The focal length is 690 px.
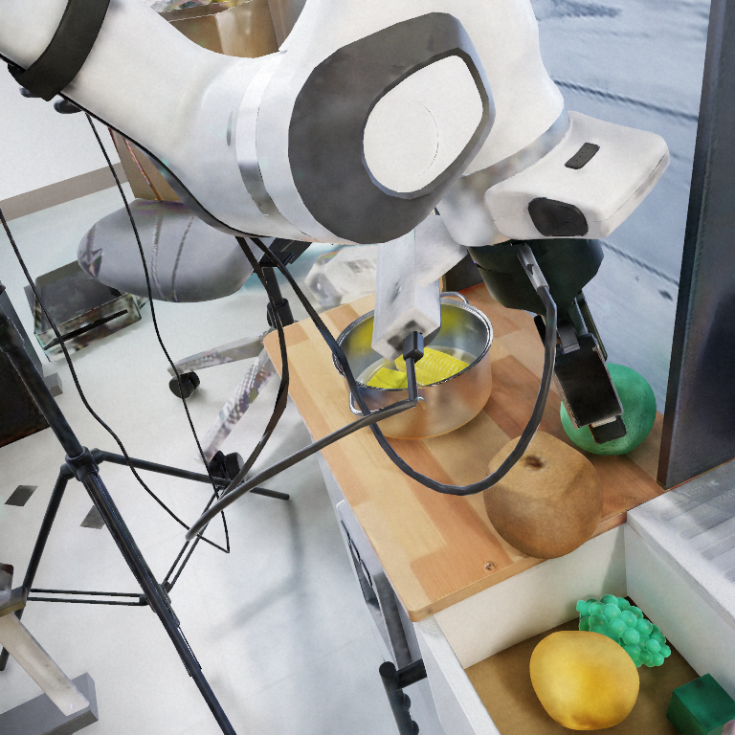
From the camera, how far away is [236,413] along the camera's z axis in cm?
141.9

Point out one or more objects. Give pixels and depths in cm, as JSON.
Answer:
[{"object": "yellow fruit toy", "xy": [597, 687], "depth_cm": 41.5}, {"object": "light stand", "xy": [88, 468], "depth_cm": 90.9}]

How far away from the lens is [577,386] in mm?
414

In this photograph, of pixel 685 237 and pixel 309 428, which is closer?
pixel 685 237

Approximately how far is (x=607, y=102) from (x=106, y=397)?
1.606 meters

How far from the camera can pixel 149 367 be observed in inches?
74.56

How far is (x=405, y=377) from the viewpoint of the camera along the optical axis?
59.0 cm

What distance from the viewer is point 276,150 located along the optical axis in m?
0.297

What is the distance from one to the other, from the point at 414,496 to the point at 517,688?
0.149 m

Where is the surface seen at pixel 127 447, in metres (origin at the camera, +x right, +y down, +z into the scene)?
(-0.560, 0.187, 1.615)

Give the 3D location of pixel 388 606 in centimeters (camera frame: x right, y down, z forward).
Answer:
(1.9, 21.5, 62.3)

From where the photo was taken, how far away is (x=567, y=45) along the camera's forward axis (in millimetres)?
486

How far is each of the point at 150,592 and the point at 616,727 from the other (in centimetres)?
64.0

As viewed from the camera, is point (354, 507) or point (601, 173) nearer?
point (601, 173)

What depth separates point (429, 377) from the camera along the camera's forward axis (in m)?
0.596

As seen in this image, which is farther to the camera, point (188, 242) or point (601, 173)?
point (188, 242)

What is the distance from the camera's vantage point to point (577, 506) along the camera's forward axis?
423 mm
